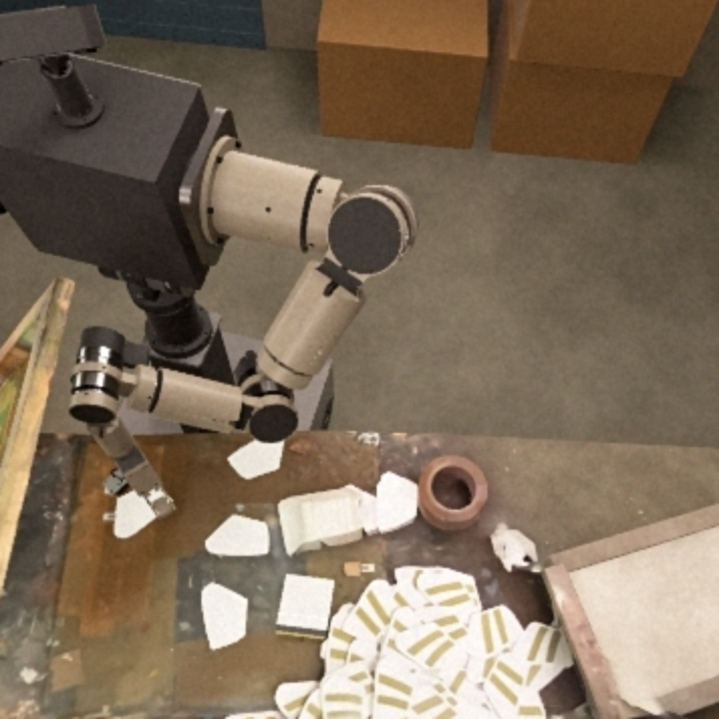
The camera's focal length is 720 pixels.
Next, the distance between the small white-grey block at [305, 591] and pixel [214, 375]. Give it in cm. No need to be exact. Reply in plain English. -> Going straight from the small white-grey block at [305, 591] to pixel [214, 375] covers 66 centimeters.
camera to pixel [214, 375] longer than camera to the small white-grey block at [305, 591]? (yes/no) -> Yes.
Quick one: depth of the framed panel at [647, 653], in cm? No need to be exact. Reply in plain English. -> The distance between the lens and the framed panel at [647, 653] is 104 centimeters.
